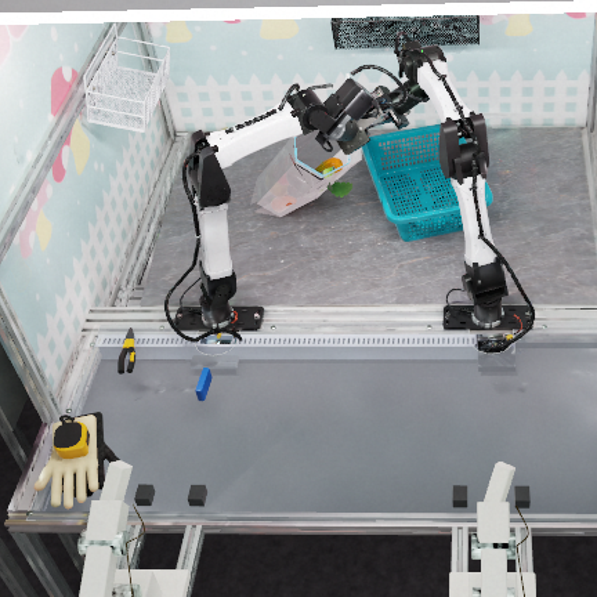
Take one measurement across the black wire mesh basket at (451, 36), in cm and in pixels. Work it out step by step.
Actual size ~ 35.7 cm
Opposite edges: (333, 33), (479, 30)
Size in pixels = sqrt((479 - 333)**2 + (33 - 30)**2) = 146 px
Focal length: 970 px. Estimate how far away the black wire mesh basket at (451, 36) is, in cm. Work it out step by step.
Depth = focal length * actual size / size in pixels = 970 * 35.7 / 146 = 237.2 cm
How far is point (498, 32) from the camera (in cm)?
255.6
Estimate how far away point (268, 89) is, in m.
2.70
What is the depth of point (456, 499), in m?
1.80
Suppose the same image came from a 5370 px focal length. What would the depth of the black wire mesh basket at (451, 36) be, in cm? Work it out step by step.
Depth = focal length * actual size / size in pixels = 5370 * 35.7 / 146 = 1313.1 cm
